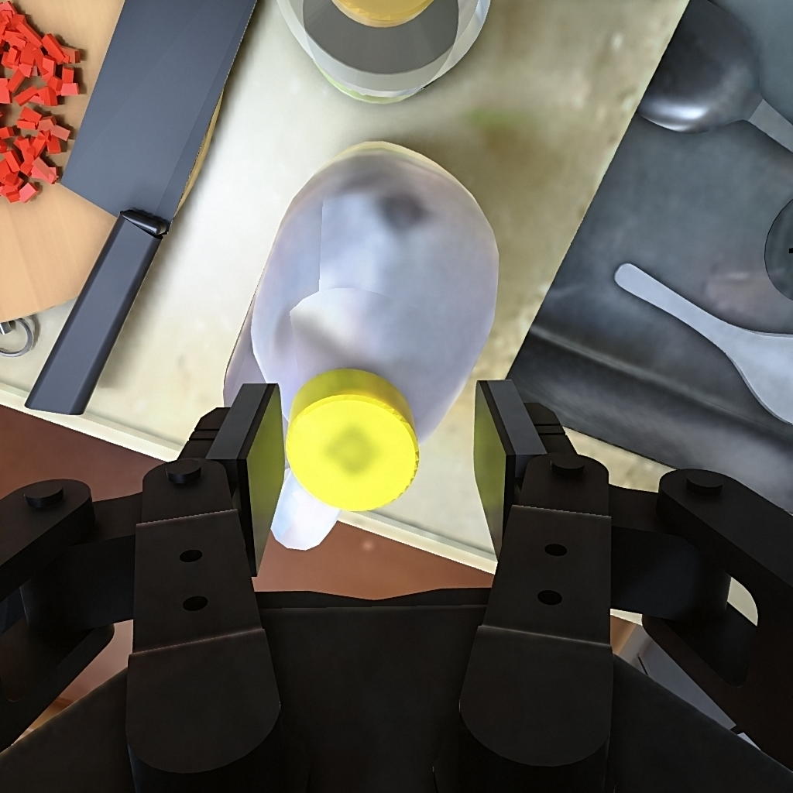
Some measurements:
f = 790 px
What's the z-distance of the black handled knife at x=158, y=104 from the camera? A rough figure will do. Say it as you would aloud.

thirty-nine centimetres

Checking: how far is the chopped red chili at x=24, y=63 from my camera right now? A rough figure will do. Say it as you would aloud.

thirty-eight centimetres

What movement along the gripper's own three axes takes its tips to the spot at pixel x=664, y=446? A rough figure will do. Say it as you would aloud.

nineteen centimetres right, sixteen centimetres down and thirty-four centimetres forward

Would moving the gripper 10 centimetres in its pointing direction leave it still before the spot at pixel x=16, y=277?

yes

